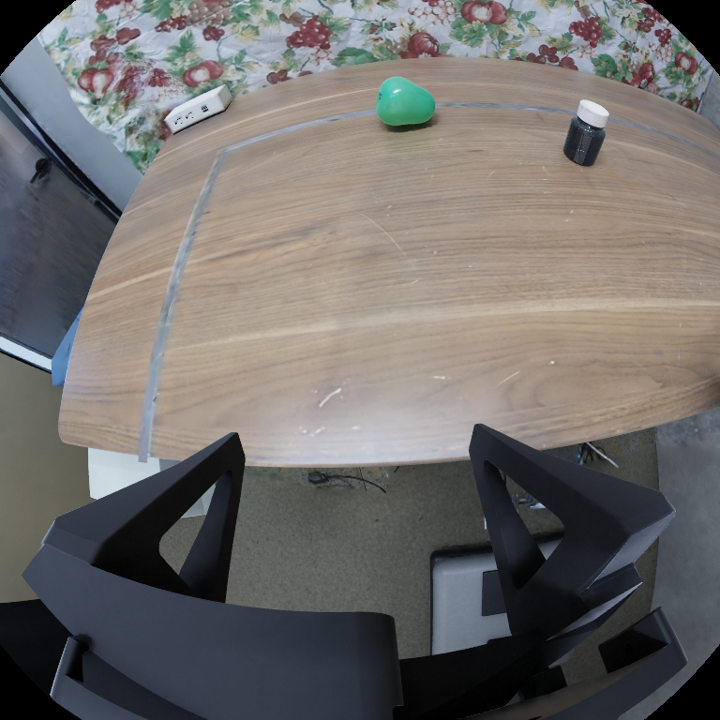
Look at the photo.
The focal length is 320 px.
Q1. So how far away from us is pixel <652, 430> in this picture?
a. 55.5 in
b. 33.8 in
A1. b

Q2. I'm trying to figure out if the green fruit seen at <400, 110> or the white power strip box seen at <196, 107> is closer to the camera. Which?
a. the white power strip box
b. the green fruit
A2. b

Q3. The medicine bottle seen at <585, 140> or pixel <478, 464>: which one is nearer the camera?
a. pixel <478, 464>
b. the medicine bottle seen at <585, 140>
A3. a

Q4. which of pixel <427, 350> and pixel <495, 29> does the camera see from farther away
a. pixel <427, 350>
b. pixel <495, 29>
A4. b

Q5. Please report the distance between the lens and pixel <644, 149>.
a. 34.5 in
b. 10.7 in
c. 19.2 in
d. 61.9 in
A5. b

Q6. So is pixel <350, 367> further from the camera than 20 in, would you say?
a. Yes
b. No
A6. b

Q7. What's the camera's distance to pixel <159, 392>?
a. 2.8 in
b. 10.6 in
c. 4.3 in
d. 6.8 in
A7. b

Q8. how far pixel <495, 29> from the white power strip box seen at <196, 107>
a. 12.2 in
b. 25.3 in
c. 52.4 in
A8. b

